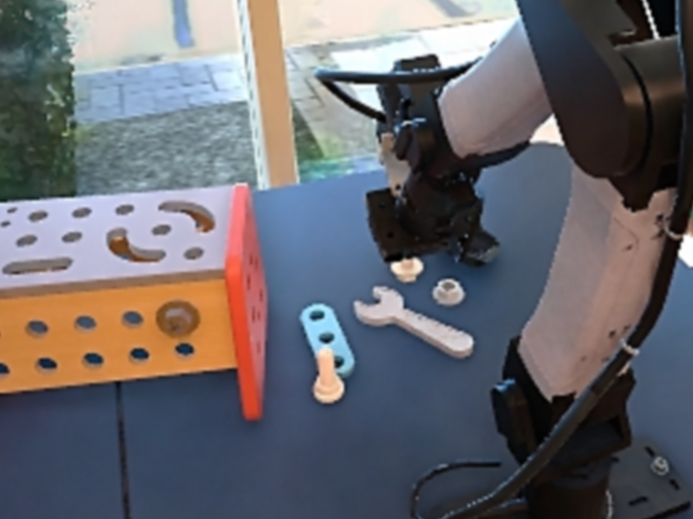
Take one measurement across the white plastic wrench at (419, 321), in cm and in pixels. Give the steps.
Physical size ≈ 10.9 cm
Edges: (374, 304), (472, 341)
Apparent size = sqrt((472 - 374)^2 + (341 - 304)^2) = 105 px
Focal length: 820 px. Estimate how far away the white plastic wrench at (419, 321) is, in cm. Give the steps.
Distance from the camera = focal length * physical size / apparent size = 820 * 10.9 / 105 = 85.1 cm
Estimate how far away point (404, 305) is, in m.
0.836
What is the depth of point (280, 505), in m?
0.631
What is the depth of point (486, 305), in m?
0.839
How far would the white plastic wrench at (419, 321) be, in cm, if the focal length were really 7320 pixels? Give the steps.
Distance from the camera = focal length * physical size / apparent size = 7320 * 10.9 / 105 = 759.9 cm
